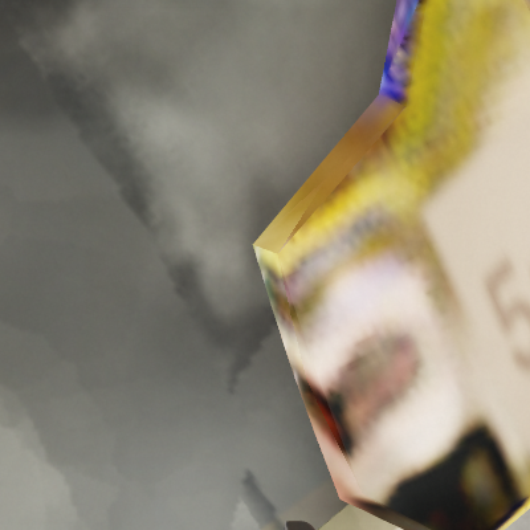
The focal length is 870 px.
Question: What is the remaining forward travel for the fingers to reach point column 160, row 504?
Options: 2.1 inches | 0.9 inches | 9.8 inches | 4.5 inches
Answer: 2.1 inches

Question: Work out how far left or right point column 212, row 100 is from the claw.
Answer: Right: 0.4 inches.

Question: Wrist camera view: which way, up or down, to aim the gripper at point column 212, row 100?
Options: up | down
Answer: up

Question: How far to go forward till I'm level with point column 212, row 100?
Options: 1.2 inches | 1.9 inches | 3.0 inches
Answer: 3.0 inches

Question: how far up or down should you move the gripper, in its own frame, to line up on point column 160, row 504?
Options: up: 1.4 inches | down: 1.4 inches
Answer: down: 1.4 inches

